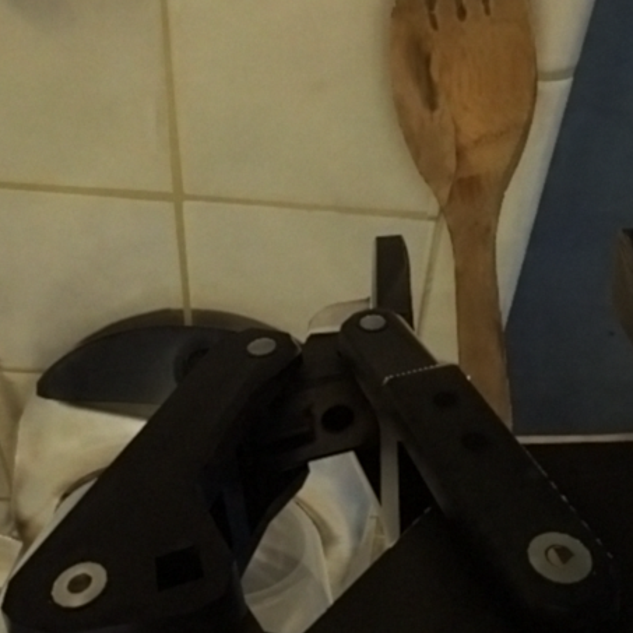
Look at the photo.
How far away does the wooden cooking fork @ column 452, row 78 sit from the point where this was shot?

26.2 cm

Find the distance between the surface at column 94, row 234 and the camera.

32.6 cm

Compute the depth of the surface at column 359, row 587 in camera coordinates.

8.1 cm

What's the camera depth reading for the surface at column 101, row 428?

33.5 cm

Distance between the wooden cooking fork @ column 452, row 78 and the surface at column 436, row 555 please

21.6 cm

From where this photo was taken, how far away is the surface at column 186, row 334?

35.2 cm

